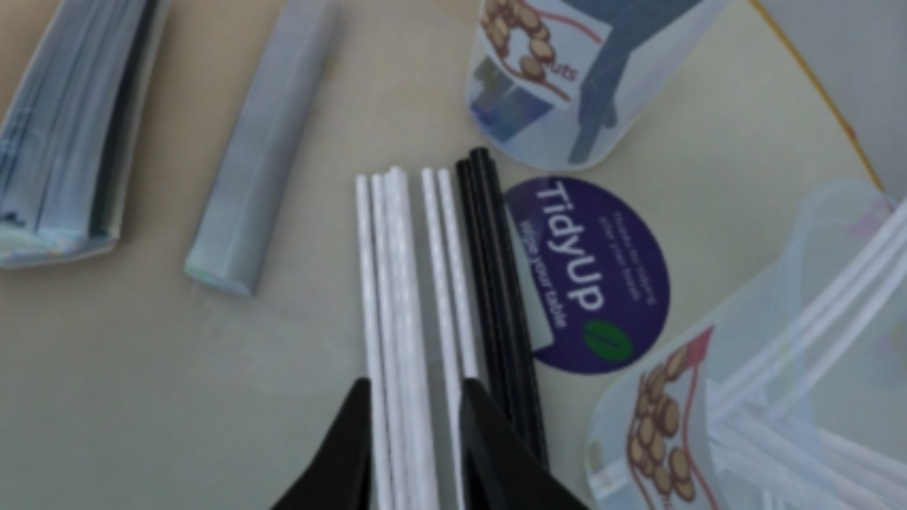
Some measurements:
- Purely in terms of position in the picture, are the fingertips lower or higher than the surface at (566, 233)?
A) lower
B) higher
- A) lower
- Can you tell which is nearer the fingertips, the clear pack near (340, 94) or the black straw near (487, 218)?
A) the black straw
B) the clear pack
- A) the black straw
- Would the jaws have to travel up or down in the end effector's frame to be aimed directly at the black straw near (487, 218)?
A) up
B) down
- B) down
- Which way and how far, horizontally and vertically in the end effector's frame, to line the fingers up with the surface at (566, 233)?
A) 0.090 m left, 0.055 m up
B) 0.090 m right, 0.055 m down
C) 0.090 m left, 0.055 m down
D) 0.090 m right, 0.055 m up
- B) 0.090 m right, 0.055 m down
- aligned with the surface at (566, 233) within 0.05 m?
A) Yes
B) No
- B) No
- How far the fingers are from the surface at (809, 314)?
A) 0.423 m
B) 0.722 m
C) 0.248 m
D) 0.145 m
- D) 0.145 m
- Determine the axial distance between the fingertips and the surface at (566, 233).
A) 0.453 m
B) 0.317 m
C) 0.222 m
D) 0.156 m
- D) 0.156 m
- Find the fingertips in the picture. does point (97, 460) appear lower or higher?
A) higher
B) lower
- B) lower
